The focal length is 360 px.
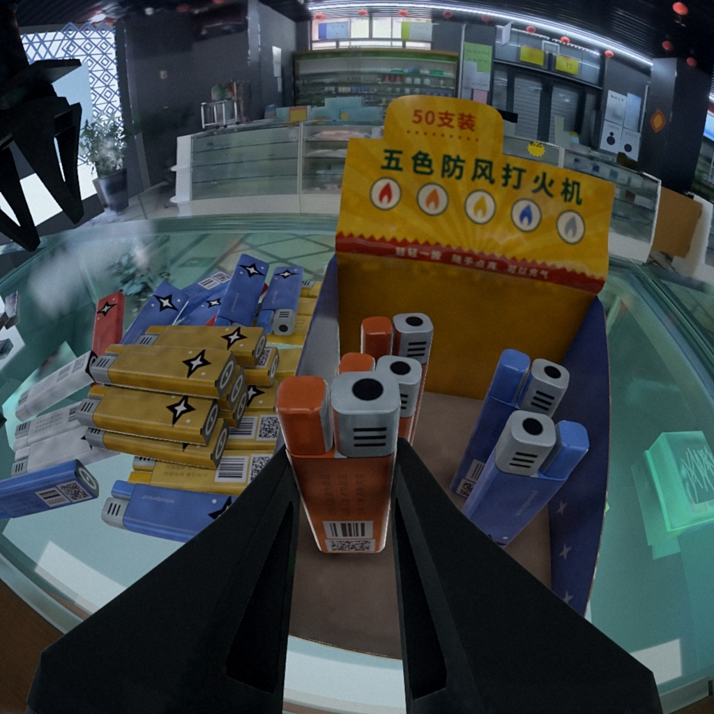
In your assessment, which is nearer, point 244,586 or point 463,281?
point 244,586

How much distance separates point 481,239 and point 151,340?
7.48 inches

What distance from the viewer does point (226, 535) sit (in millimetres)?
50

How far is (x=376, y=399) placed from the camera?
0.220 ft

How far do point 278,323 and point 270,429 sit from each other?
80 millimetres

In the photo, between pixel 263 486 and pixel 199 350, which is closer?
pixel 263 486

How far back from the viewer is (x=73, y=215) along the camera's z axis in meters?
0.158

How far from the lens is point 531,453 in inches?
3.33

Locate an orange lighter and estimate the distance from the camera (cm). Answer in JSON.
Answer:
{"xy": [351, 475], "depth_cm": 7.9}

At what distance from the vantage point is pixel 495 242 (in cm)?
14.5

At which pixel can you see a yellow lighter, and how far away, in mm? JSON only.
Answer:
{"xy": [156, 406], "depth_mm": 153}

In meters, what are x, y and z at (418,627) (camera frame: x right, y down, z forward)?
(0.013, 0.059, 0.061)

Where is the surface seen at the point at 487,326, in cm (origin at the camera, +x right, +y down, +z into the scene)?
(6.7, -1.5, 17.3)

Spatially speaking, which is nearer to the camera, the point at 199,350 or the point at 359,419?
the point at 359,419

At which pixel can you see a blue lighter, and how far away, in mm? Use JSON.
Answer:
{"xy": [544, 464], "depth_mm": 90}

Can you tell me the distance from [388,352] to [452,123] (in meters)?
0.113

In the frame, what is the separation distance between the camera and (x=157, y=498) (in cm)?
14.0

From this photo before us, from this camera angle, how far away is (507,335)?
0.173 metres

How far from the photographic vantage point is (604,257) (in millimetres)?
133
